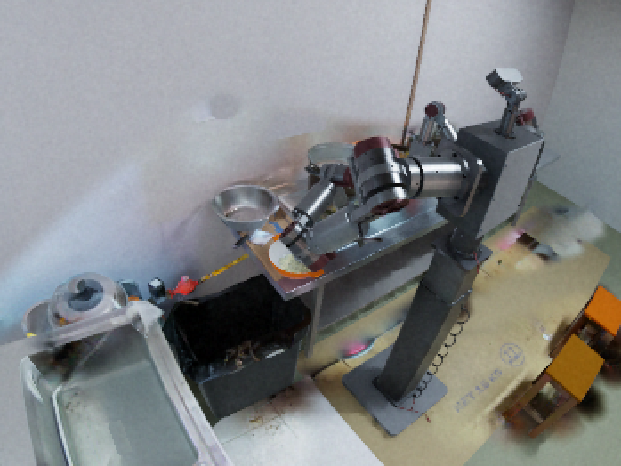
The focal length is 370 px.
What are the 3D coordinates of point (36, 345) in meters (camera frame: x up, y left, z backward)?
(-0.380, 0.857, -0.911)

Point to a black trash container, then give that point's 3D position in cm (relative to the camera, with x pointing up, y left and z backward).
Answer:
(201, 337), at (-47.0, 47.9, -156.1)

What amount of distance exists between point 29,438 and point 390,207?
1.116 metres

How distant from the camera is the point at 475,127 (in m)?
0.942

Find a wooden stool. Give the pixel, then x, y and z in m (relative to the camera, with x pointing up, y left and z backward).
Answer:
[602, 306], at (-0.484, -1.722, -1.695)

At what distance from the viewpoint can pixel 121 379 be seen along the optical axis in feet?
3.644

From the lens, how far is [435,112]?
4.571ft

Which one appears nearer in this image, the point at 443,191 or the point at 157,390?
the point at 443,191

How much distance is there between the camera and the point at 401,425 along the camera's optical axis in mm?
1586

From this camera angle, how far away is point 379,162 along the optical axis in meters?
0.780

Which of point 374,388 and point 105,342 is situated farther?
point 374,388

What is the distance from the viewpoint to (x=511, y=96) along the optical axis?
0.850 metres

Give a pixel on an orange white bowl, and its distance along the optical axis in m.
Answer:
[276, 251], 1.342 m

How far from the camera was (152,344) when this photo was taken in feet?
3.321

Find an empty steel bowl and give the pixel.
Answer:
(235,205)

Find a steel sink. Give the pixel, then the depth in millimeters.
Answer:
[145,461], 904 millimeters

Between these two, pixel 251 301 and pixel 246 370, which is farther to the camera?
pixel 251 301

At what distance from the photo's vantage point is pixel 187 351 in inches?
50.21

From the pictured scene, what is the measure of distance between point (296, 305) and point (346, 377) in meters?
0.574

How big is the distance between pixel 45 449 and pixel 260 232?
1.109m

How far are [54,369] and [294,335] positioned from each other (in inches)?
35.02

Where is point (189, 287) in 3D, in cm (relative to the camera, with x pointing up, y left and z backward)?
(-22.8, 49.4, -145.5)
